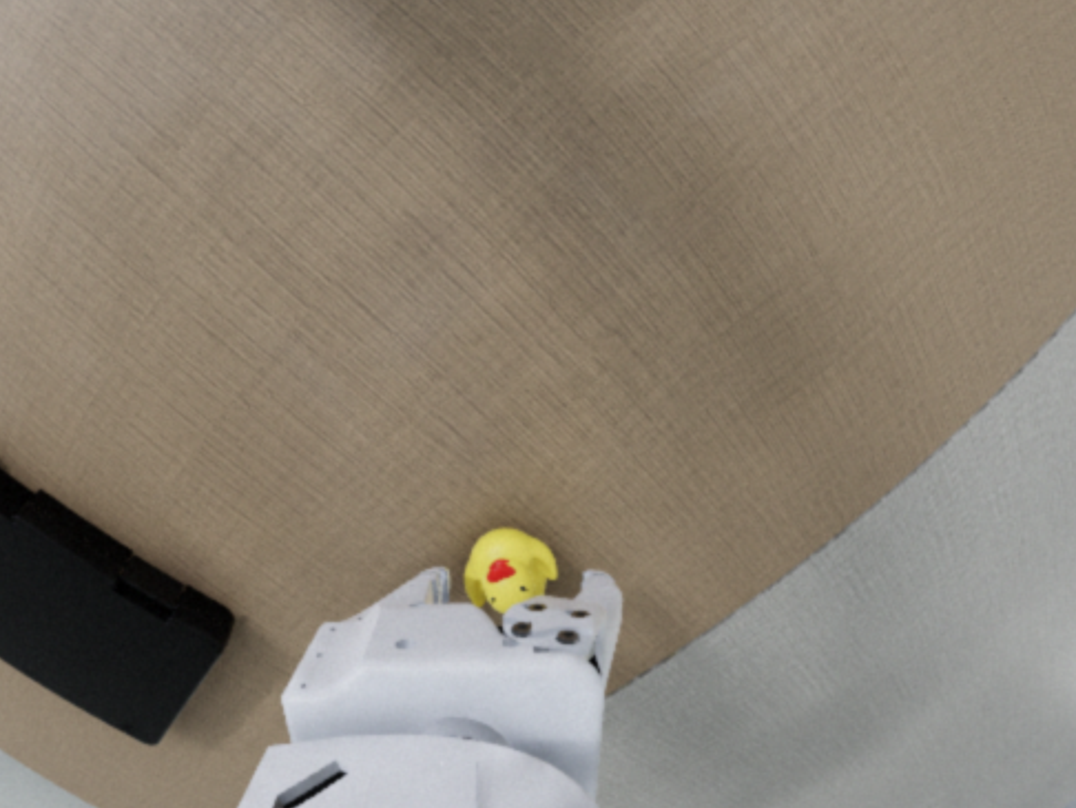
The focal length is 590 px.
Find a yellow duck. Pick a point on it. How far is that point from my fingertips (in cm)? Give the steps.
Where the fingertips would meet: at (486, 576), depth ≈ 20.8 cm
Yellow duck: at (501, 567), depth ≈ 19.4 cm
Ahead = object depth - fingertip depth = 19.4 - 20.8 = -1.4 cm
Right of the fingertips ≈ 0.5 cm
Down from the fingertips ≈ -0.5 cm
Distance = √(ahead² + right² + down²) = √((-1.4)² + 0.5² + (-0.5)²) = 1.6 cm
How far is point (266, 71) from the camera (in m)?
0.129
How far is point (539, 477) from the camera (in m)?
0.203
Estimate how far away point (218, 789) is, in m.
0.307
